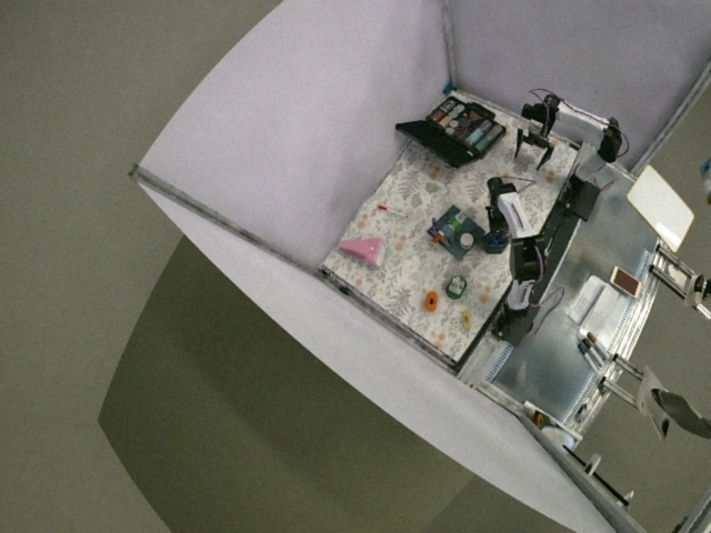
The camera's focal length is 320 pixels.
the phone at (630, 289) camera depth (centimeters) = 97
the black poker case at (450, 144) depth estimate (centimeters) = 129
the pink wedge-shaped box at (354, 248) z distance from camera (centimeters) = 132
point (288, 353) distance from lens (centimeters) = 217
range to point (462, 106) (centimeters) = 135
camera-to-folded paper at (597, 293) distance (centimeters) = 103
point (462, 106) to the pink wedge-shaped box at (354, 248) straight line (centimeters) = 86
